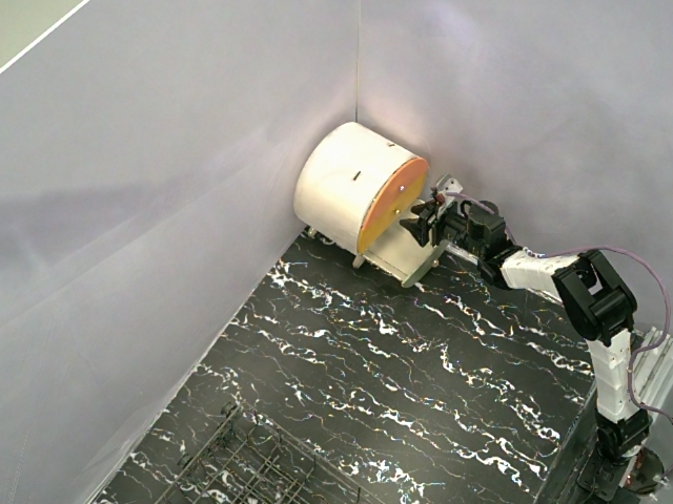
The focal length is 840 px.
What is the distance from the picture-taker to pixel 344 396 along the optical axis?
5.545 feet

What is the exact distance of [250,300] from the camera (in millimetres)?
1807

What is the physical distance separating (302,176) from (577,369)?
0.68 m

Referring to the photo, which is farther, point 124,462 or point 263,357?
point 263,357

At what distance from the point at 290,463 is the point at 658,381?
75.4cm

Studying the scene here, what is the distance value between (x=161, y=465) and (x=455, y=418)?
1.898ft

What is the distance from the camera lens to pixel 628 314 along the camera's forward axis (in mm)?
1376

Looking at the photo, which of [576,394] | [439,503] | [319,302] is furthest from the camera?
[319,302]

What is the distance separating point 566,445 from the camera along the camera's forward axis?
164.4cm

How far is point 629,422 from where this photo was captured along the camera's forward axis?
1.48 m

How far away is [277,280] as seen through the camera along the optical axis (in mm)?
1832

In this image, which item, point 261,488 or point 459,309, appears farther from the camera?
point 459,309

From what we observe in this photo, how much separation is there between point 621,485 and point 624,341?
0.35 m

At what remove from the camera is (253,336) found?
1.76 m

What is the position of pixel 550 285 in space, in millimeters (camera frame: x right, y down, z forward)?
(366, 57, 1443)

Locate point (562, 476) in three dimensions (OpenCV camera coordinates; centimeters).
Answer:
(43.1, 42.9, 161.2)

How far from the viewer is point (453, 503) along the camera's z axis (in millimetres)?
1576

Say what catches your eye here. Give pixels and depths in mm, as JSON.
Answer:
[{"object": "dark wire dish rack", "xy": [190, 463], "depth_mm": 1523}]
